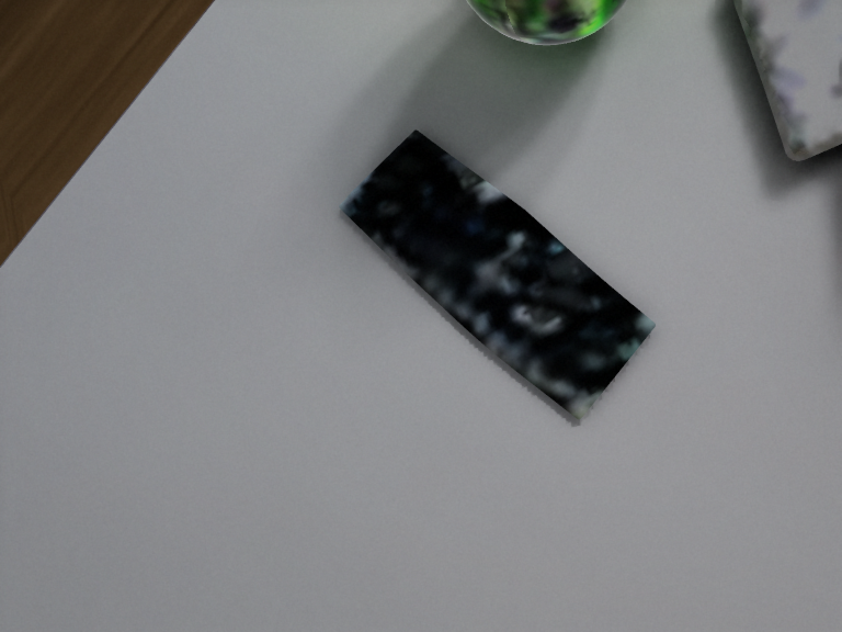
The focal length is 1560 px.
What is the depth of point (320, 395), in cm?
51.1
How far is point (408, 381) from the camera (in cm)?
50.2
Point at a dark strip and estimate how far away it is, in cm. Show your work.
Position in the image: (561, 351)
Endpoints: (454, 318), (539, 221)
Size in the image = sqrt((539 - 454)^2 + (318 - 221)^2) = 129 px
True size ≈ 4.1 cm
Depth = focal length * true size / size in the image = 1560 * 4.1 / 129 = 49.6 cm
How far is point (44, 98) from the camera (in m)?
1.518
